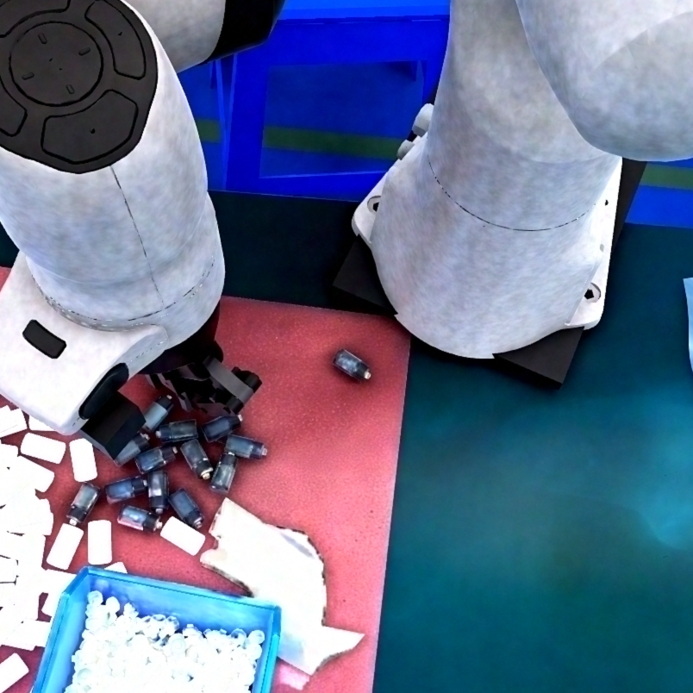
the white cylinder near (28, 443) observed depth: 0.67 m.
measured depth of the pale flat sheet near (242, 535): 0.66 m.
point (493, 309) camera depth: 0.68 m.
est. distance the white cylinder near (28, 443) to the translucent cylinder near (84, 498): 0.05 m.
